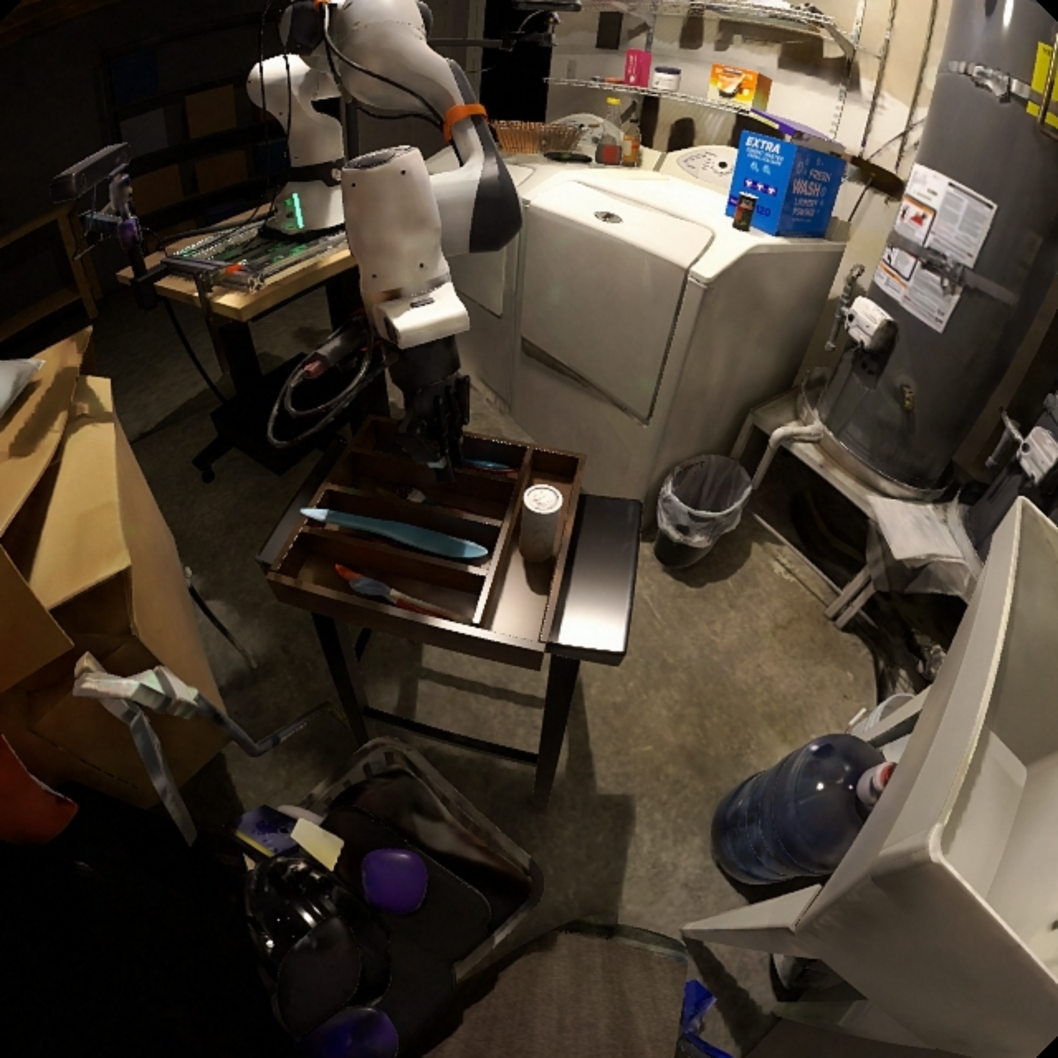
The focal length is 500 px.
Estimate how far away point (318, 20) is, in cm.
35.8
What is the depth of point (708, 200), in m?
1.123
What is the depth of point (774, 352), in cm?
126.7
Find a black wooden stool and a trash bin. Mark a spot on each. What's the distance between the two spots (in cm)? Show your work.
Black wooden stool: pixel (589, 620), depth ≈ 54.1 cm
Trash bin: pixel (723, 485), depth ≈ 145.7 cm
Difference in the image plane ≈ 57.5 cm
Depth difference = 145.7 - 54.1 = 91.6 cm
Distance = sqrt(difference in the image plane^2 + depth difference^2) = sqrt(57.5^2 + 91.6^2) = 108.2 cm
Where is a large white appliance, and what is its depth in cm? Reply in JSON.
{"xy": [620, 273], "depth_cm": 107.3}
